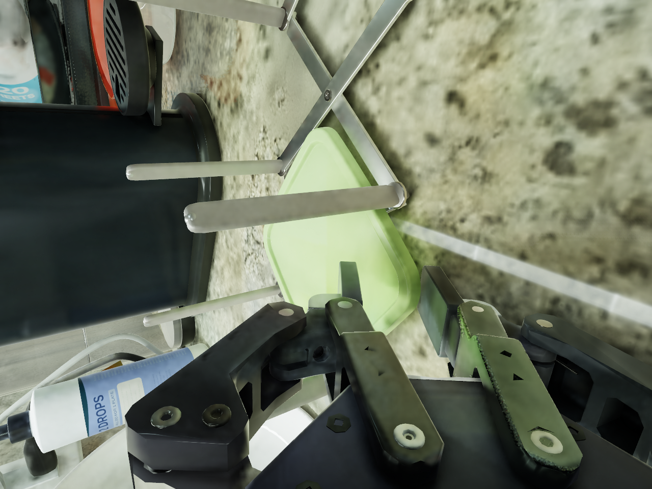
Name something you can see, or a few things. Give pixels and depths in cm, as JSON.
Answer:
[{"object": "metal dish rack", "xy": [219, 218], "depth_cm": 13.0}, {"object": "black slotted disc", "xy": [131, 90], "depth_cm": 29.3}]

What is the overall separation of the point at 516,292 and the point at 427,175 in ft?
0.193

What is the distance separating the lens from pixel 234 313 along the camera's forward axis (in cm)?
39.3

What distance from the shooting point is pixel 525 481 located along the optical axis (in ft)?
0.237

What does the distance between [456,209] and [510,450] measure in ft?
0.336

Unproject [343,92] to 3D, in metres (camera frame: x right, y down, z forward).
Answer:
(0.009, -0.078, 0.207)

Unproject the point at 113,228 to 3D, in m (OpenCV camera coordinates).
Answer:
(-0.187, -0.014, 0.352)

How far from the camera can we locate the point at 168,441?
0.074 metres

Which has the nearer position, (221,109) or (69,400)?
(221,109)

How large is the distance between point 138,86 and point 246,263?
15.8cm

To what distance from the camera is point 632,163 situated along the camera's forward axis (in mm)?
110

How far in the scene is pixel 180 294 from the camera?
0.453 meters

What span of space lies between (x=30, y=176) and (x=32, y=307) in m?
0.137

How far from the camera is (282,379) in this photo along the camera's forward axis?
0.122 meters

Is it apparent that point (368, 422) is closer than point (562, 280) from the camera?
Yes

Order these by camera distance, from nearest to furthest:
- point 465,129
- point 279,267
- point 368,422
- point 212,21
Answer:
point 368,422, point 465,129, point 279,267, point 212,21

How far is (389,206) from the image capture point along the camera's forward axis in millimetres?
172

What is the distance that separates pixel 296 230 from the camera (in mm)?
241
